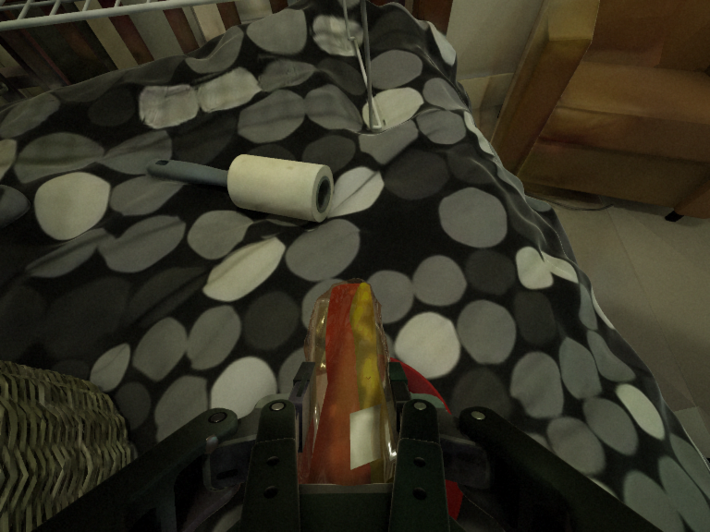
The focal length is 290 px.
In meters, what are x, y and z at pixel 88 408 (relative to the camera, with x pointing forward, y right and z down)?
(0.215, -0.197, 0.105)

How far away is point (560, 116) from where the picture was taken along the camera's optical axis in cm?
101.8

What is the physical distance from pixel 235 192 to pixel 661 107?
1398 millimetres

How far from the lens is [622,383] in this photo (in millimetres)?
257

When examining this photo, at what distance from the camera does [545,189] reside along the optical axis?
136.6cm

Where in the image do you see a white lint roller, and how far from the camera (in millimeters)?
(243, 183), 310 millimeters

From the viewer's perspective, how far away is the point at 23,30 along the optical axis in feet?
1.982

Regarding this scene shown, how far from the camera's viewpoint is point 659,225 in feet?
4.062

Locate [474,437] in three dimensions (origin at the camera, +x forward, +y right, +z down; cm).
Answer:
(9.1, 3.7, 5.3)

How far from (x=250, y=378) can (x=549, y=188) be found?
157.6cm

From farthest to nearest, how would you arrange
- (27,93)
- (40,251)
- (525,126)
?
(27,93)
(525,126)
(40,251)

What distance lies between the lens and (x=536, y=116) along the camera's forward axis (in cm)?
101.6

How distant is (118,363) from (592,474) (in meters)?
0.379

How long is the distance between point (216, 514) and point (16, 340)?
0.243 meters

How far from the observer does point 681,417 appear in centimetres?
88.1

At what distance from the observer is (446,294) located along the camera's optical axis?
10.16 inches

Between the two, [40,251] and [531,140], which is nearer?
[40,251]

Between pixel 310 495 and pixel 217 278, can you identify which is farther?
pixel 217 278
